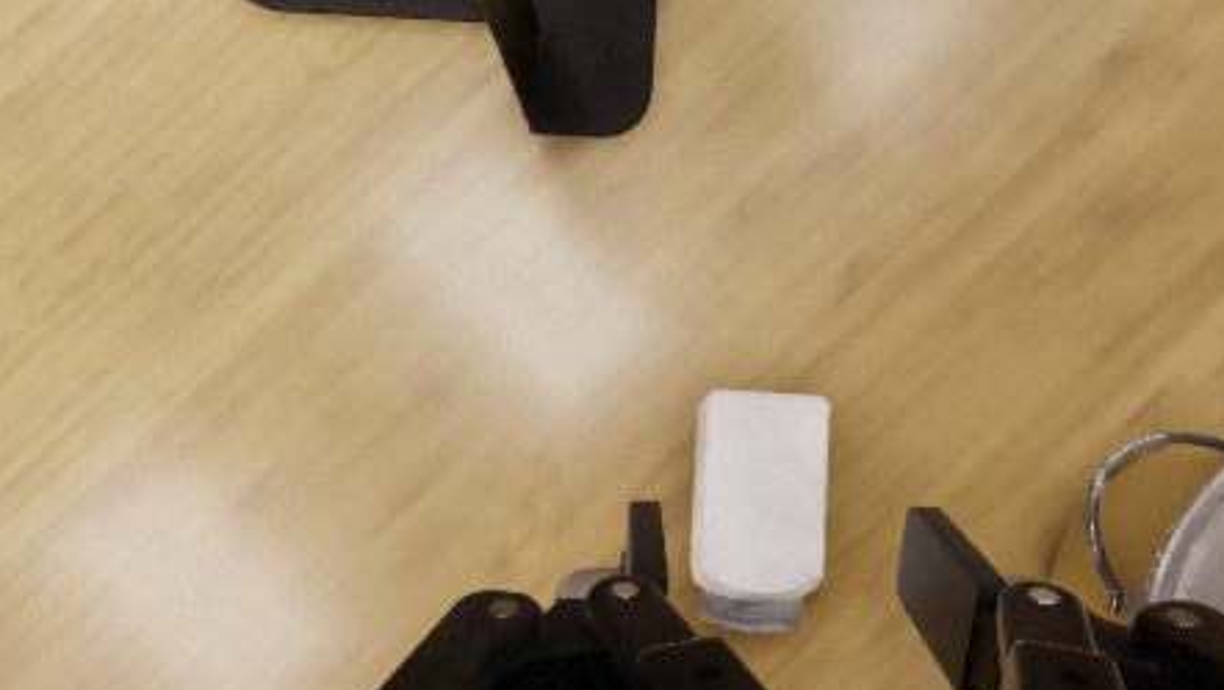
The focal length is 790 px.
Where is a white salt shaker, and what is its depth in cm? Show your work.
Pixel: (779, 547)
Edges: (755, 600), (765, 394)
Span in pixels = √((765 - 755)² + (600 - 394)²) = 206 px
Physical span ≈ 5.7 cm
Distance from the camera = focal length × physical span / span in pixels = 790 × 5.7 / 206 = 21.9 cm
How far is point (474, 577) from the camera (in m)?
0.254
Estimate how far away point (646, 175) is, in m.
0.256
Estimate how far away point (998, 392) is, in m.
0.256
